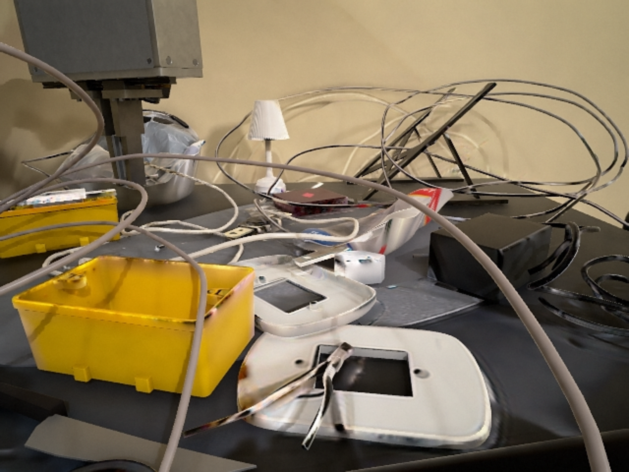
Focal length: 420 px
Guess how far the black folding stand at (433,138) is from the lens. Reply in plain English.
Around 52.2 cm.
Guess how far the spot at (389,249) is from the lens. Reply in plain English.
Around 36.0 cm.
Guess how far the white cover plate at (351,295) is from the lens. Reply in plain English.
Around 29.8 cm.
Guess how far the grey wire coil at (572,396) is from the lens. Reply in plain English.
Around 8.5 cm.
Guess how far the spot at (486,362) is from the lens. Reply in plain English.
Around 22.5 cm.
Guess how far the spot at (387,377) is from the lens. Reply in plain English.
Around 21.5 cm.
